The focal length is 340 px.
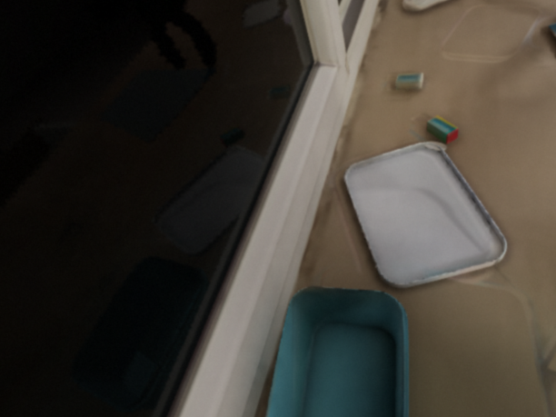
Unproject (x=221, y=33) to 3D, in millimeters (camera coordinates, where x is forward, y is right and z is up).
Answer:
(256, -42, 130)

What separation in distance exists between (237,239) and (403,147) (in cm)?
26.8

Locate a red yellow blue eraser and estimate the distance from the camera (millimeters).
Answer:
[443, 132], 419 millimeters

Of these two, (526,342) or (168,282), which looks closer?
(168,282)

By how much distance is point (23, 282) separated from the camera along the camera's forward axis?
0.14 meters

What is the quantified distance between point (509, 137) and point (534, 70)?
13.2 cm

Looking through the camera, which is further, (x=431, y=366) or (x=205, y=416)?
(x=431, y=366)

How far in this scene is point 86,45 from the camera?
161 millimetres

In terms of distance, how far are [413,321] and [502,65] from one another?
392 millimetres

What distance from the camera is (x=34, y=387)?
0.483 feet

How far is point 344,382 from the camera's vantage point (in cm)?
29.6

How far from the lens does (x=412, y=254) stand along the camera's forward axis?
0.35 meters

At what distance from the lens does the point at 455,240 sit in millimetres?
345

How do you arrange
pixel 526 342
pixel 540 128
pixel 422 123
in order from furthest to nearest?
pixel 422 123, pixel 540 128, pixel 526 342

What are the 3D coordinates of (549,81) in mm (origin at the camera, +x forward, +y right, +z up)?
(440, 342, 160)

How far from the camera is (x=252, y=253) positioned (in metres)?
0.29

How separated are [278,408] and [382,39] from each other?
23.78 inches

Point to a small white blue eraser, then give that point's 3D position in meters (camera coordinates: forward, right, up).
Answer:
(400, 84), at (0.509, 0.179, 0.182)

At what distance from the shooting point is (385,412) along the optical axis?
27.4 centimetres

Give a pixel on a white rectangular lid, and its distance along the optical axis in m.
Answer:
(417, 203), 0.385 m
